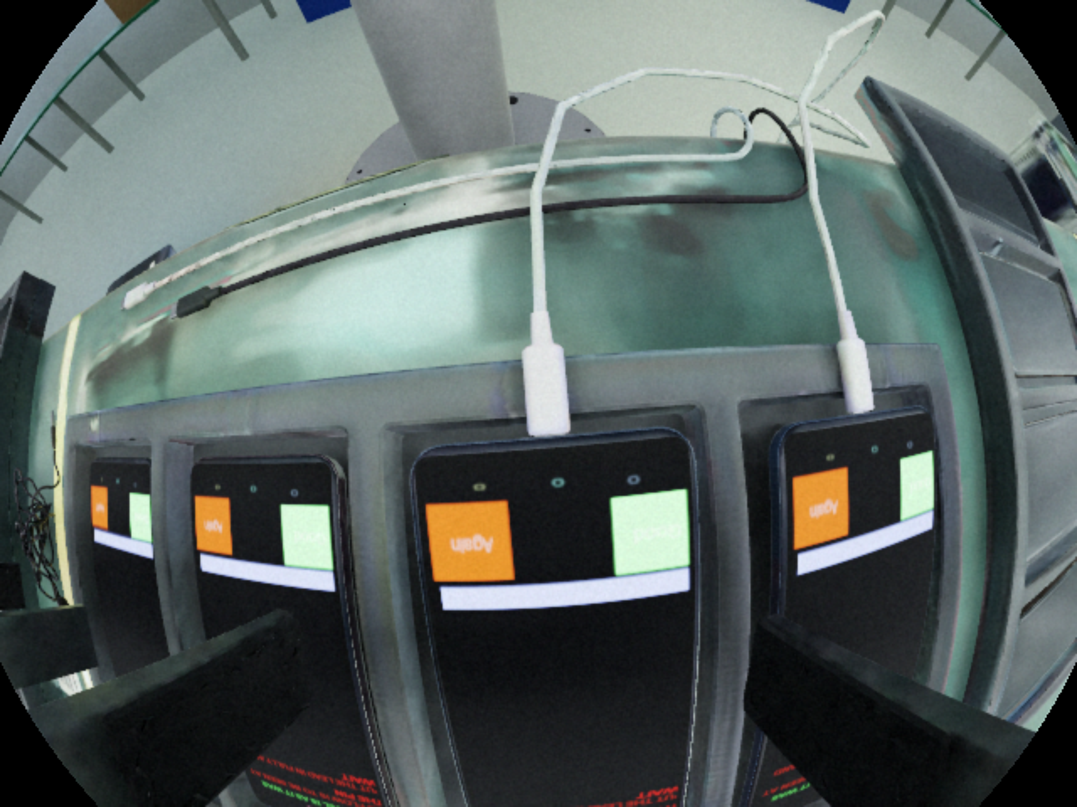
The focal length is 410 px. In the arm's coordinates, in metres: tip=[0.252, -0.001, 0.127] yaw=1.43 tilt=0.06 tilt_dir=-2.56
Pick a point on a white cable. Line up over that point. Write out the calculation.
White cable: at (830, 259)
Going straight down, the gripper lands at: (532, 640)
Error right in the picture ≈ 0.098 m
Error up in the picture ≈ 0.109 m
Picture right, in the arm's axes = (cos(yaw), sin(yaw)) = (cos(1.43), sin(1.43)) = (0.140, 0.990)
Picture up, in the arm's axes = (-sin(yaw), cos(yaw)) = (-0.990, 0.140)
Move = error right * picture right + error up * picture up = 0.098 * (0.140, 0.990) + 0.109 * (-0.990, 0.140) = (-0.094, 0.112) m
Goal = tip + move = (0.252, -0.001) + (-0.094, 0.112) = (0.158, 0.111) m
Distance to move = sqrt((-0.094)^2 + 0.112^2) = 0.146 m
Lined up to begin with (within 0.02 m)? 0.146 >= 0.02, so no
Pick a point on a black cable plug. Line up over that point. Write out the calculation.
Black cable plug: at (184, 303)
Going straight down, the gripper lands at: (532, 640)
Error right in the picture ≈ -0.169 m
Error up in the picture ≈ 0.116 m
Picture right, in the arm's axes = (cos(yaw), sin(yaw)) = (cos(1.43), sin(1.43)) = (0.140, 0.990)
Picture up, in the arm's axes = (-sin(yaw), cos(yaw)) = (-0.990, 0.140)
Move = error right * picture right + error up * picture up = -0.169 * (0.140, 0.990) + 0.116 * (-0.990, 0.140) = (-0.139, -0.151) m
Goal = tip + move = (0.252, -0.001) + (-0.139, -0.151) = (0.113, -0.152) m
Distance to move = sqrt((-0.139)^2 + (-0.151)^2) = 0.205 m
Lined up to begin with (within 0.02 m)? 0.205 >= 0.02, so no
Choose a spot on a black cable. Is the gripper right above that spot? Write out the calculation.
Black cable: at (668, 200)
Going straight down, the gripper lands at: (532, 640)
Error right in the picture ≈ 0.051 m
Error up in the picture ≈ 0.147 m
Picture right, in the arm's axes = (cos(yaw), sin(yaw)) = (cos(1.43), sin(1.43)) = (0.140, 0.990)
Picture up, in the arm's axes = (-sin(yaw), cos(yaw)) = (-0.990, 0.140)
Move = error right * picture right + error up * picture up = 0.051 * (0.140, 0.990) + 0.147 * (-0.990, 0.140) = (-0.138, 0.071) m
Goal = tip + move = (0.252, -0.001) + (-0.138, 0.071) = (0.114, 0.070) m
Distance to move = sqrt((-0.138)^2 + 0.071^2) = 0.155 m
Lined up (within 0.02 m)? 0.155 >= 0.02, so no
